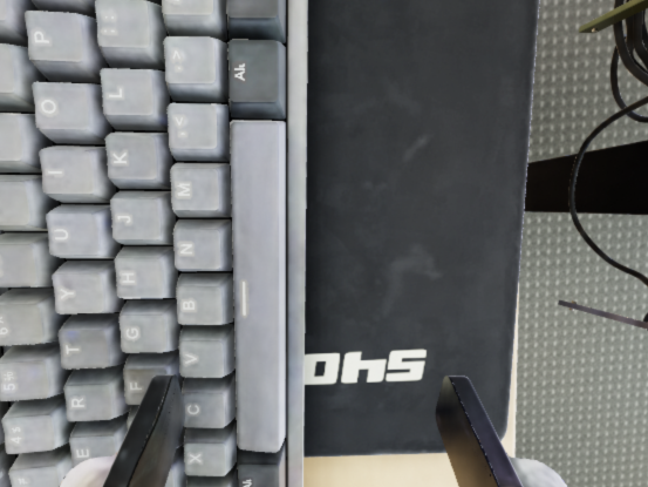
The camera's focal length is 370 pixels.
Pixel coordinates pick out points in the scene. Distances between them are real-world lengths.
- Report the point-to-point distance between the spot at (181, 440) and the spot at (207, 21).
- About 6 inches.
- How far is the spot at (517, 236) located from the spot at (253, 164)?
- About 4 inches.
- Does the spot at (517, 236) appear closer to the camera than the spot at (181, 440) in this picture?
- No.
- what depth is the spot at (361, 277) at
- About 6 inches.
- Need depth of the spot at (253, 164) from the camera.
- About 5 inches.
- Need depth of the spot at (272, 54) from the camera.
- About 5 inches.
- Estimate the real-world distance between the spot at (361, 277) and the spot at (73, 44).
- About 5 inches.
- depth of the spot at (73, 44)
- About 4 inches.
